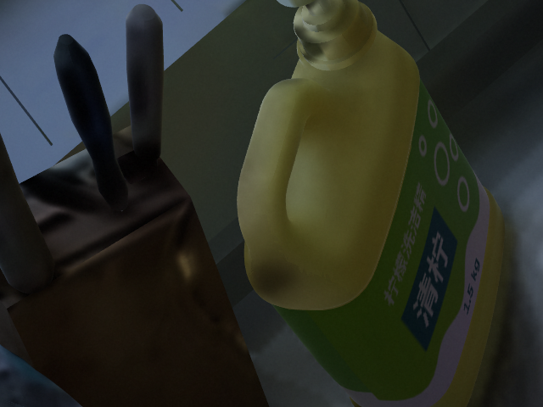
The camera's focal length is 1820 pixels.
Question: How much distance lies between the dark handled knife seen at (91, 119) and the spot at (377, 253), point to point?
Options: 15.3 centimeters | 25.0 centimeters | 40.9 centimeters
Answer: 15.3 centimeters

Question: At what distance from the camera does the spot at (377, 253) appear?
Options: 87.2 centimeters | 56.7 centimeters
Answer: 87.2 centimeters

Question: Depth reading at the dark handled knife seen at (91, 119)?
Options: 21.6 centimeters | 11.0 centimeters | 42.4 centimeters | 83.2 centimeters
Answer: 83.2 centimeters

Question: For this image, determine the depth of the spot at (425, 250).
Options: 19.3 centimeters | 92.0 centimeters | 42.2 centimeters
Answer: 92.0 centimeters

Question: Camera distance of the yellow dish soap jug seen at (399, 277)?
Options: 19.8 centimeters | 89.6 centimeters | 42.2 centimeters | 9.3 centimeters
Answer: 89.6 centimeters

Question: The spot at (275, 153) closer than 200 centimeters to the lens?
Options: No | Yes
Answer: Yes

